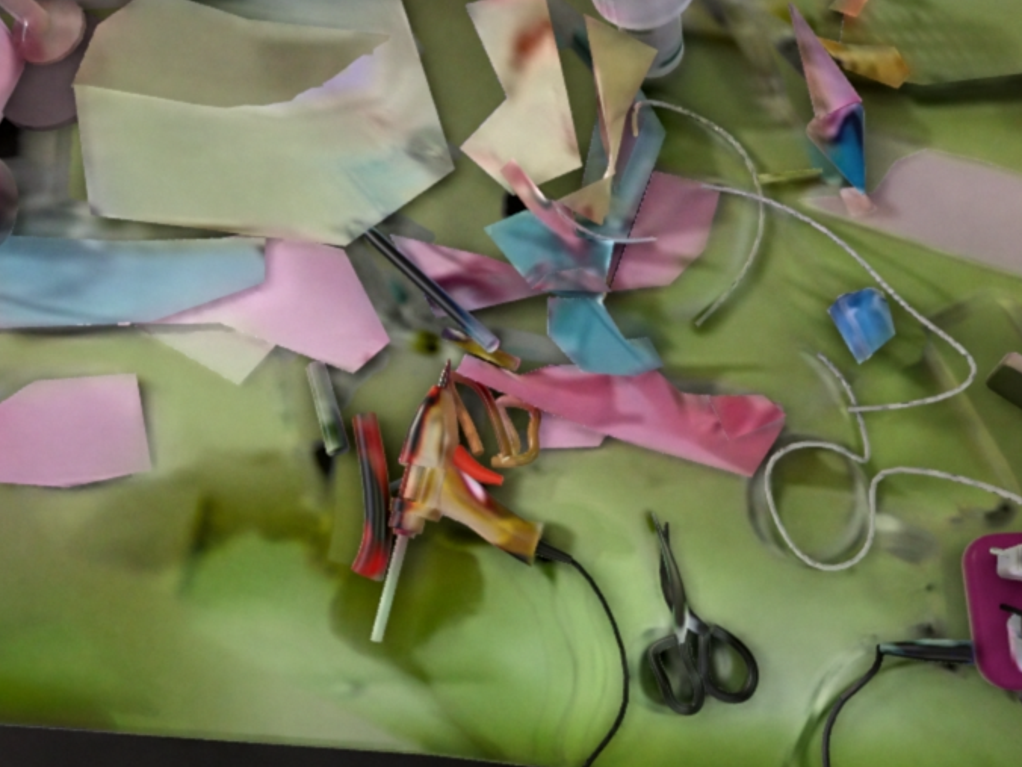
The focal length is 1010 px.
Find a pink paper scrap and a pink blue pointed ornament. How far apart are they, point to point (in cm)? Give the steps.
Pink paper scrap: at (26, 439), depth ~ 81.6 cm
Pink blue pointed ornament: at (844, 114), depth ~ 76.8 cm
Difference in the image plane ~ 69.5 cm
Depth difference = 81.6 - 76.8 = 4.8 cm
Total distance = sqrt(difference in the image plane**2 + depth difference**2) = sqrt(69.5**2 + 4.8**2) = 69.7 cm
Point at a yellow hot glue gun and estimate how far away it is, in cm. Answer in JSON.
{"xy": [439, 468], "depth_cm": 73.4}
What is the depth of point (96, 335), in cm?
84.0
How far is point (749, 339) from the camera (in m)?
0.764
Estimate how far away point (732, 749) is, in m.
0.690
